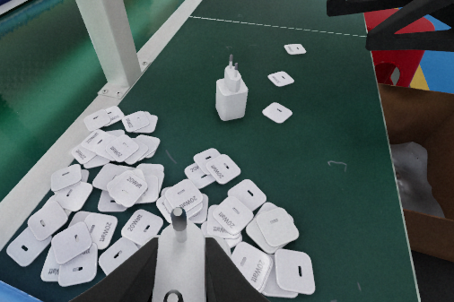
Should the end effector go left or right so it's aligned with the blue tray at pixel column 4, row 294? -> left
Should the end effector go left or right so it's aligned with the white face plate at pixel column 249, row 185? -> right
Should the end effector go left or right so it's aligned with the face plate at pixel column 114, row 147? -> left
